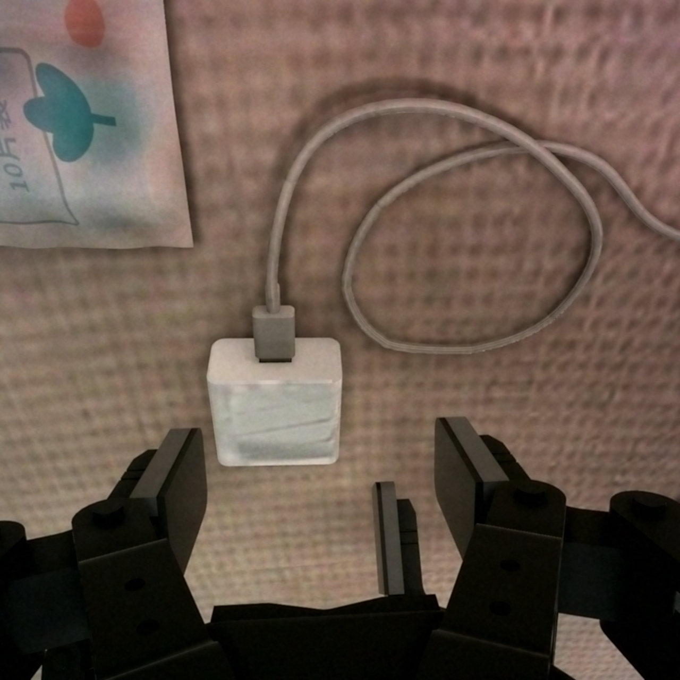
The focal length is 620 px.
What is the distance between the camera and the white charger block at 277,417? Tell me briefly. -> Maybe 24.8 cm.
What distance is there between the spot at pixel 634,344 and the white cable at 345,120? Tell me briefly. -> roughly 16.4 cm
Is the spot at pixel 634,344 more than 40 cm from where the picture was taken? (Y/N) -> N
Find the distance between the cable plug at 267,346 and the camera. Answer in a sentence. -> The camera is 23.8 cm from the cable plug at 267,346.
What is the distance between the cable plug at 267,346 and the white charger block at 277,417, measured point to point? Tell me briefly. -> 3.0 cm
quick check: the white cable at 345,120 or the spot at pixel 484,424 closer to cam? Answer in a sentence. -> That would be the white cable at 345,120.
Tell me how far into the scene the spot at pixel 255,652 sits, measured from the camera. Answer in a sentence. -> The spot at pixel 255,652 sits about 7.6 cm away.
